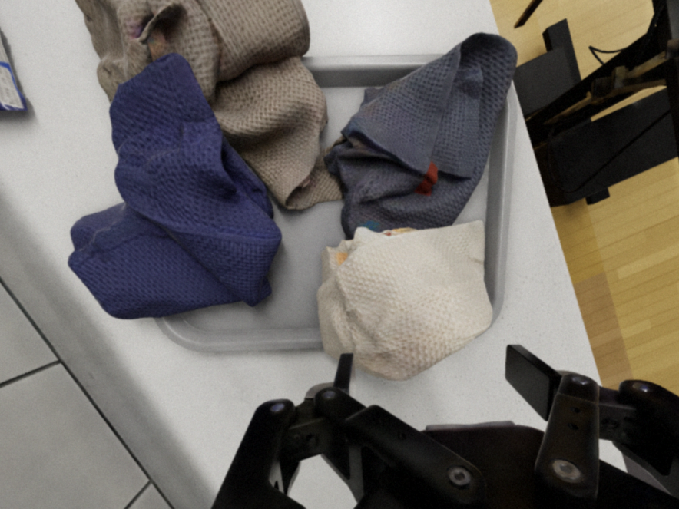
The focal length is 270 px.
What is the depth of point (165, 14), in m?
0.203
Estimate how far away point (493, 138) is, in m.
0.294
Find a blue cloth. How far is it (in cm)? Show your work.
Pixel: (187, 190)
Opposite edges: (69, 267), (242, 159)
Span in the image = sqrt((242 - 69)^2 + (267 - 159)^2) = 204 px
Real span: about 19.8 cm
Distance from the camera = focal length * real span / span in the image = 270 * 19.8 / 204 = 26.2 cm
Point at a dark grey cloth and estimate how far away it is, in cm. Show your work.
Pixel: (399, 169)
Opposite edges: (363, 101), (483, 172)
Span in the image = sqrt((483 - 363)^2 + (172 - 101)^2) = 139 px
Real span: about 14.1 cm
Distance from the camera = focal length * real span / span in the image = 270 * 14.1 / 139 = 27.4 cm
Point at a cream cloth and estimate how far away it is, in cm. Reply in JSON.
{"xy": [404, 282], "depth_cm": 23.9}
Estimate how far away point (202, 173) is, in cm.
23.6
